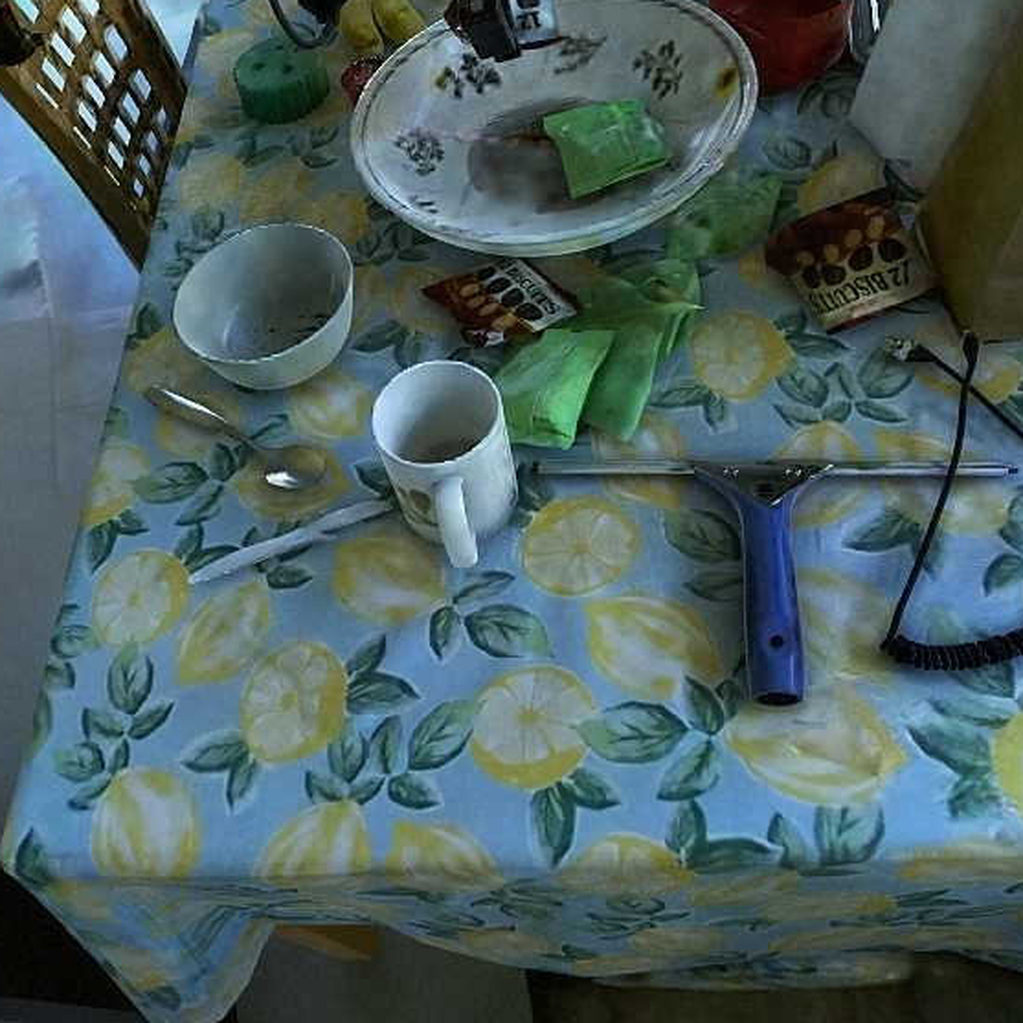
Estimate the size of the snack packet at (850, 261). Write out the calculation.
True size ≈ 8.7 cm
Edges: (793, 285), (910, 237)
Size in the image = √((910 − 793)² + (285 − 237)²) = 126 px
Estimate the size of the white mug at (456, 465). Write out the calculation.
True size ≈ 12.7 cm
Edges: (414, 365), (487, 538)
Size in the image = √((487 − 414)² + (538 − 365)²) = 188 px
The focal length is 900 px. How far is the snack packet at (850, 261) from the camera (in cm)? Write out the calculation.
Depth = focal length × true size / size in the image = 900 × 8.7 / 126 = 62.1 cm
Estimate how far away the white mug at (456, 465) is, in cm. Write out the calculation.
Depth = focal length × true size / size in the image = 900 × 12.7 / 188 = 60.8 cm
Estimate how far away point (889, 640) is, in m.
0.513
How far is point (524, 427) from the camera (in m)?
0.645
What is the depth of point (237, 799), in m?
0.556
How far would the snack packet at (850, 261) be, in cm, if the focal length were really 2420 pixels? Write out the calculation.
Depth = focal length × true size / size in the image = 2420 × 8.7 / 126 = 167.1 cm
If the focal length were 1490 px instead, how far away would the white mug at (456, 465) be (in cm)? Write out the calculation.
Depth = focal length × true size / size in the image = 1490 × 12.7 / 188 = 100.7 cm
